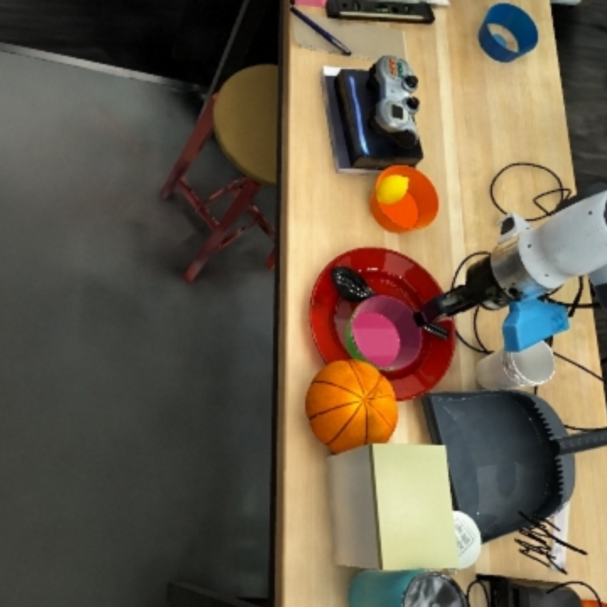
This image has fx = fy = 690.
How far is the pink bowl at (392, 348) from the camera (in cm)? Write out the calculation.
Physical span ≈ 11.9 cm
Edge pixels: (368, 298), (402, 367)
Span in the image = √((402 - 368)² + (367 - 298)²) = 77 px
Distance = focal length × physical span / span in the image = 690 × 11.9 / 77 = 106.6 cm
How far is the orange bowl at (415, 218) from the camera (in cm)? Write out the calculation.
Physical span ≈ 12.5 cm
Edge pixels: (369, 199), (438, 199)
Span in the image = 438 - 369 = 69 px
Distance = focal length × physical span / span in the image = 690 × 12.5 / 69 = 125.0 cm
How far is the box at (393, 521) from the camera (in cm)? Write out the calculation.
Physical span ≈ 15.5 cm
Edge pixels: (389, 443), (396, 569)
Span in the image = √((396 - 389)² + (569 - 443)²) = 126 px
Distance = focal length × physical span / span in the image = 690 × 15.5 / 126 = 84.9 cm
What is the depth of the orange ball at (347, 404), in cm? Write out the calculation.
Physical span ≈ 12.8 cm
Edge pixels: (307, 413), (394, 394)
Span in the image = √((394 - 307)² + (413 - 394)²) = 89 px
Distance = focal length × physical span / span in the image = 690 × 12.8 / 89 = 99.2 cm
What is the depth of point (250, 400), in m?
2.057
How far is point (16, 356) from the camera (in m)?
1.911
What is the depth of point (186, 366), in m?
2.036
